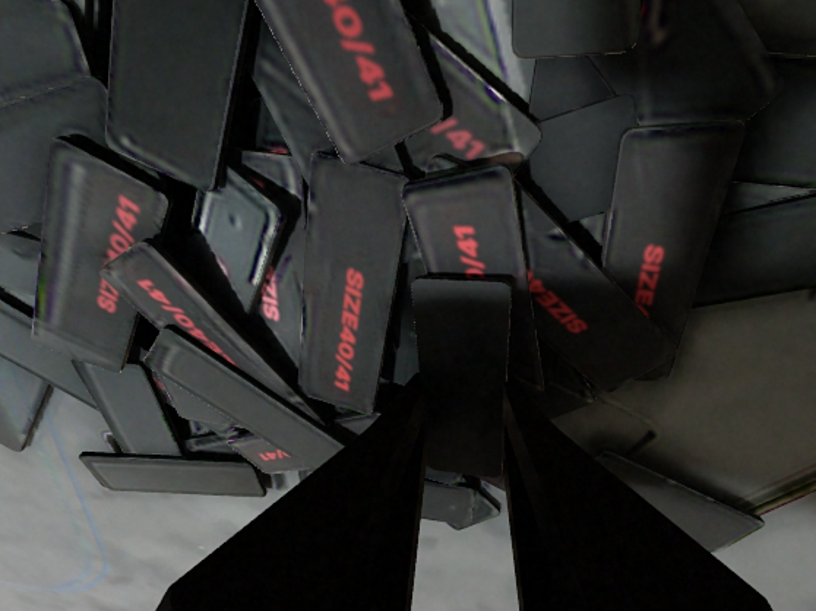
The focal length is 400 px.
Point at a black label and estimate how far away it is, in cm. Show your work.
Position in the image: (470, 393)
Edge pixels: (419, 374), (507, 378)
Size in pixels = √((507 - 419)² + (378 - 374)²) = 88 px
Real size ≈ 2.3 cm
Distance = focal length · real size / size in pixels = 400 · 2.3 / 88 = 10.5 cm
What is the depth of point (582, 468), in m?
0.065
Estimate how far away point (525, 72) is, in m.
0.083
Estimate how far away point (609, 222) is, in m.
0.089
